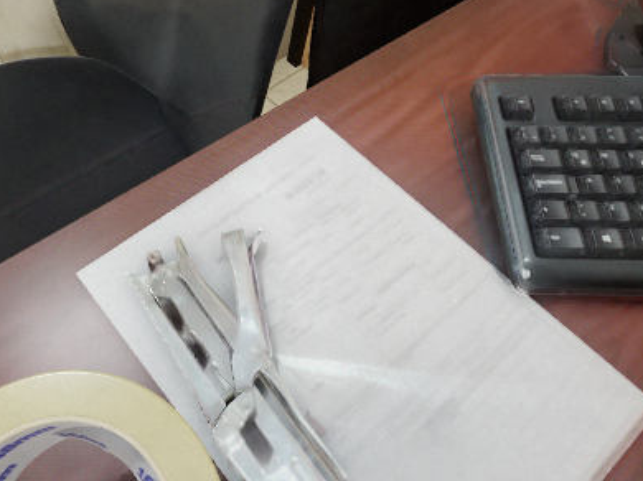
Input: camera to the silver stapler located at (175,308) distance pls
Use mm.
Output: 271 mm.
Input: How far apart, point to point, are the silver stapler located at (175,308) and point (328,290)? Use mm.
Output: 100 mm.
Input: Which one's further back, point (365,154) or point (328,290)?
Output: Point (365,154).
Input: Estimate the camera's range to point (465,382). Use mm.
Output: 303 mm.
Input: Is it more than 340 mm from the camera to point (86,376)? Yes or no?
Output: No.
